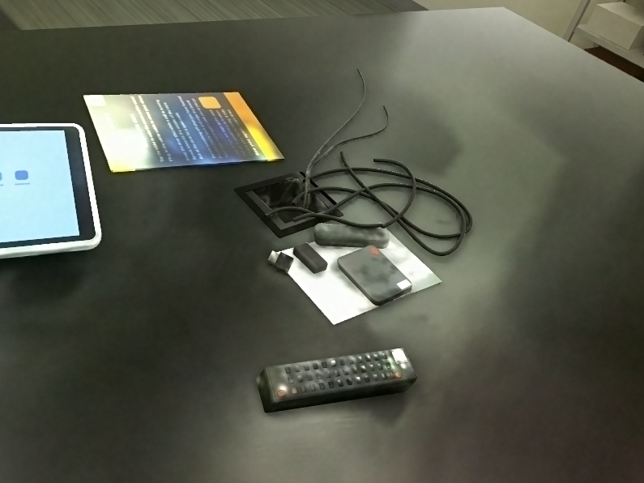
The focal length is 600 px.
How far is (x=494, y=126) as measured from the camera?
1268 millimetres

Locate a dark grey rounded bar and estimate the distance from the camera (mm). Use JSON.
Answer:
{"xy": [368, 236], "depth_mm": 842}

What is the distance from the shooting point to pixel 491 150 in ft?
3.86

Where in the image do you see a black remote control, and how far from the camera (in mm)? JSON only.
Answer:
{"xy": [285, 389], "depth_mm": 611}

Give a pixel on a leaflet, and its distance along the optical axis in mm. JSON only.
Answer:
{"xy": [182, 126], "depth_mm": 967}

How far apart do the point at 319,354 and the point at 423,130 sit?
0.63 m

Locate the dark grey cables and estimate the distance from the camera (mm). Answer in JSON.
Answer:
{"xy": [413, 179], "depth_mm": 994}

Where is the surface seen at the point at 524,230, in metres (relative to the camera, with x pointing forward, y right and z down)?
(0.981, 0.335, -0.018)

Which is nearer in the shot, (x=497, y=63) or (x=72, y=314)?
(x=72, y=314)

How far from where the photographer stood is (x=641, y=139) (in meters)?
1.41

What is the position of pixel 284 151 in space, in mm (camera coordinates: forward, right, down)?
(992, -61, -150)

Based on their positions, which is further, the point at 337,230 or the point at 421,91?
the point at 421,91

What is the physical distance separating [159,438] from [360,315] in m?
0.28

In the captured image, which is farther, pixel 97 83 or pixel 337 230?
pixel 97 83

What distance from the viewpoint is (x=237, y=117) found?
103.2cm

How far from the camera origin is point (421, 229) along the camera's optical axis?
2.960 feet

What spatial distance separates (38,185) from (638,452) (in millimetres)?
758

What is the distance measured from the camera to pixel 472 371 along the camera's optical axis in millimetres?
715

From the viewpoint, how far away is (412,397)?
66.5cm

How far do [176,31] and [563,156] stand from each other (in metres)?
0.85

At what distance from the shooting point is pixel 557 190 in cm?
111.4
